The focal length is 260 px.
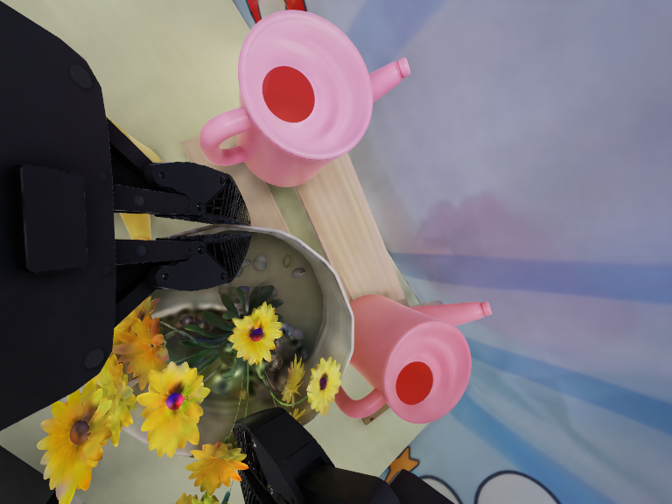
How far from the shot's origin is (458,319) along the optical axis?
27.9cm

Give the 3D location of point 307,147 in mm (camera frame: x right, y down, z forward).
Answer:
(-20, -74, 184)

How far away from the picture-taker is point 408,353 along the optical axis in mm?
229

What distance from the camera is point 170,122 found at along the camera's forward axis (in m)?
0.37

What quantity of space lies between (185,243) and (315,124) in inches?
4.95

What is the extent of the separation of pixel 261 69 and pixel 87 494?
1.955 feet

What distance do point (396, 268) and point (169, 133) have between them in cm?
43.5

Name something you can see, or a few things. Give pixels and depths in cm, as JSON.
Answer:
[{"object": "light pink watering can", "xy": [301, 89], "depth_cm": 26.3}, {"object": "coral pink watering can", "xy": [402, 346], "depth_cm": 22.4}]

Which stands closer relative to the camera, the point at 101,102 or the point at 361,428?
the point at 101,102

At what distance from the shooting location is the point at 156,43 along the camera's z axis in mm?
356

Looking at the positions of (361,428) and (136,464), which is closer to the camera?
(136,464)

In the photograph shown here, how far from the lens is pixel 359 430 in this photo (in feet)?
1.70

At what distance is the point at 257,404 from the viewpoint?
0.23m

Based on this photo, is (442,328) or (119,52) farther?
(119,52)

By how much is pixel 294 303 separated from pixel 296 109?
0.21 metres

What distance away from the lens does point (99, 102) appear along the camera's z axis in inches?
2.52

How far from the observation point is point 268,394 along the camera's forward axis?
24.0 centimetres

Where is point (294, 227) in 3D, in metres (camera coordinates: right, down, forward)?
(-0.070, -0.042, 0.441)
